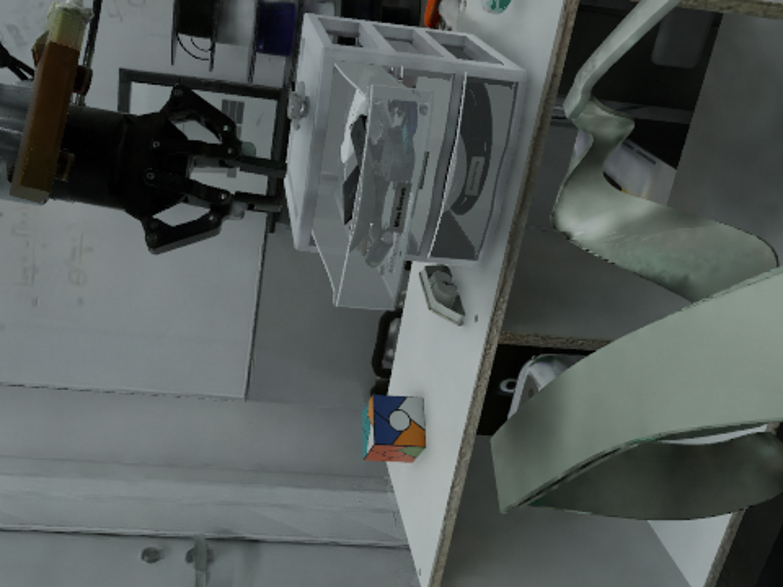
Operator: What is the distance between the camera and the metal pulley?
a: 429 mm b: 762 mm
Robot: b
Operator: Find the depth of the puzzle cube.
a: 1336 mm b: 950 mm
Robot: b
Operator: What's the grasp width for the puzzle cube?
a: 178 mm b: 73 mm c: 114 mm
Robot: b
